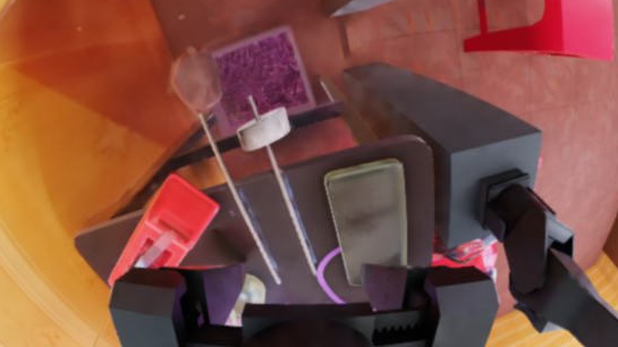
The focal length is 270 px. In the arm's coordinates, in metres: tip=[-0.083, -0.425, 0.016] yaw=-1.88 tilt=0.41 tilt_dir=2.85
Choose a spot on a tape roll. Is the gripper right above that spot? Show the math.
Tape roll: pixel (255, 134)
Going straight down, the gripper lands at: (301, 200)
Error right in the image ~ -0.039 m
Error up in the image ~ 0.075 m
Image right, in the arm's axes = (cos(yaw), sin(yaw)) = (cos(-1.88), sin(-1.88)) = (-0.304, -0.953)
Image up, in the arm's axes = (-sin(yaw), cos(yaw)) = (0.953, -0.304)
Move = error right * image right + error up * image up = -0.039 * (-0.304, -0.953) + 0.075 * (0.953, -0.304) = (0.083, 0.014) m
New position = tip + move = (-0.083, -0.425) + (0.083, 0.014) = (0.000, -0.411) m
Length of the move = sqrt(0.083**2 + 0.014**2) = 0.084 m
Lined up (within 0.02 m)? 0.084 >= 0.02, so no
